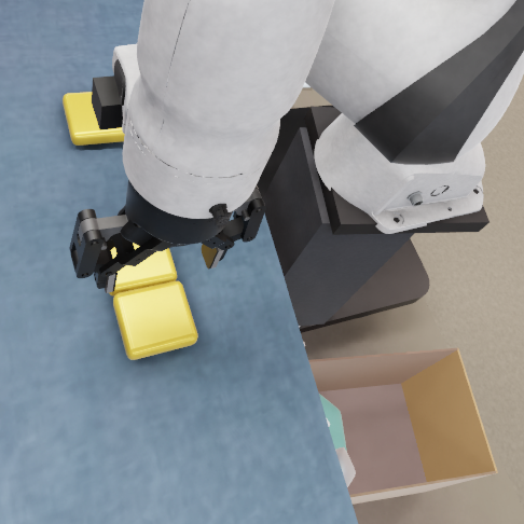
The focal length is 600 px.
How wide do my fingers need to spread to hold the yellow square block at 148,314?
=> 2.7 in
